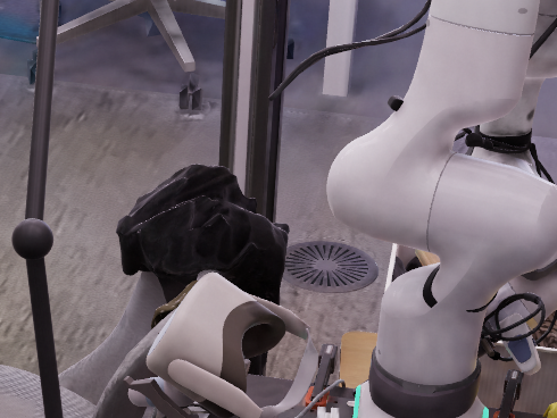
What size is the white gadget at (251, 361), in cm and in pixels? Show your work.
Physical span ≈ 17.8 cm
Edges: (175, 311), (303, 396)
Apparent span = sqrt((303 - 175)^2 + (396 - 311)^2) = 154 px
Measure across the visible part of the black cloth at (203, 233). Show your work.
Physical span ≈ 24.0 cm
Edges: (116, 232), (287, 235)
Apparent span = sqrt((287 - 116)^2 + (235 - 232)^2) = 171 px
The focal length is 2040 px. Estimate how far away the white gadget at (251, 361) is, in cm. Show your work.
Depth = focal length * physical span / apparent span = 2040 * 17.8 / 154 = 235.8 cm
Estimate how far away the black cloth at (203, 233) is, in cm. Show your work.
Depth = focal length * physical span / apparent span = 2040 * 24.0 / 171 = 286.3 cm
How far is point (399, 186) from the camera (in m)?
2.112
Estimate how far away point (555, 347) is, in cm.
282.4
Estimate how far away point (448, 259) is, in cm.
212.3
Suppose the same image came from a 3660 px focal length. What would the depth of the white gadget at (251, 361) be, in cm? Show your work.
Depth = focal length * physical span / apparent span = 3660 * 17.8 / 154 = 423.0 cm
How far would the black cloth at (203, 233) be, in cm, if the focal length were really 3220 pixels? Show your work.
Depth = focal length * physical span / apparent span = 3220 * 24.0 / 171 = 451.9 cm
